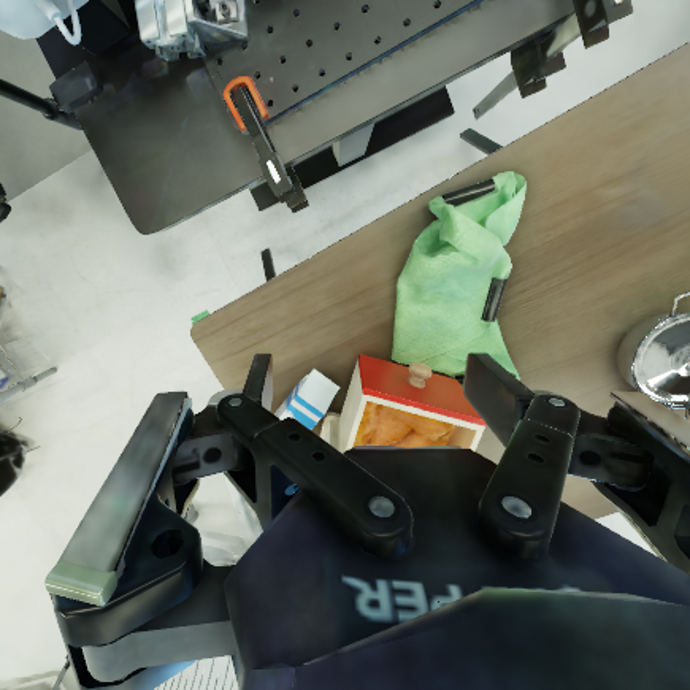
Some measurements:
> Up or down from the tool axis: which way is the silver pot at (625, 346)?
To aim directly at the silver pot at (625, 346), the end effector must shift, in its own frame, down.
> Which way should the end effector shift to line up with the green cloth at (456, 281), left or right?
With the gripper as reference, the green cloth at (456, 281) sits to the right.
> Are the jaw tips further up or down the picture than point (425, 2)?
The jaw tips are further down in the picture.
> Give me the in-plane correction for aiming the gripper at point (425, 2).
The planar move that aligns the end effector with point (425, 2) is 2.6 inches right and 8.8 inches up.
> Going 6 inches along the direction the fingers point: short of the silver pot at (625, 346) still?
yes
